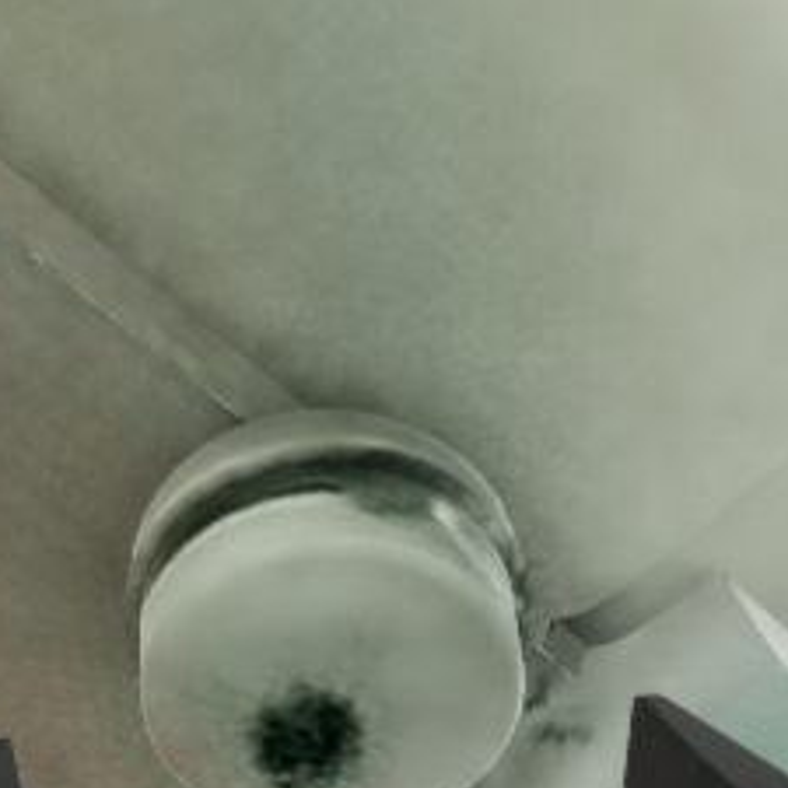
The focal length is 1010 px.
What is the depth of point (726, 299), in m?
0.13
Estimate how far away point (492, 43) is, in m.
0.11
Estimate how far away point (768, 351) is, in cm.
12.9
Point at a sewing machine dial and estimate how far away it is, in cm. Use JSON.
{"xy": [394, 646], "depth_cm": 11.5}
